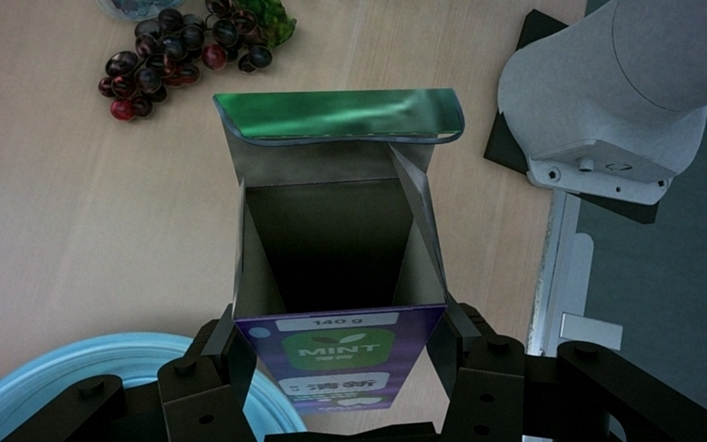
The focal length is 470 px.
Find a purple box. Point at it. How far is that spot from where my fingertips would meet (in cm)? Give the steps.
Where the fingertips would meet: pixel (340, 326), depth ≈ 15.2 cm
Purple box: pixel (346, 268), depth ≈ 19.6 cm
Ahead = object depth - fingertip depth = 19.6 - 15.2 = 4.4 cm
Right of the fingertips ≈ 0.1 cm
Down from the fingertips ≈ -1.5 cm
Straight-line distance = √(ahead² + right² + down²) = √(4.4² + 0.1² + (-1.5)²) = 4.6 cm
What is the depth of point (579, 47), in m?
0.385
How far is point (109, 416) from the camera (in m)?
0.096
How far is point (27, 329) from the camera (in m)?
0.385
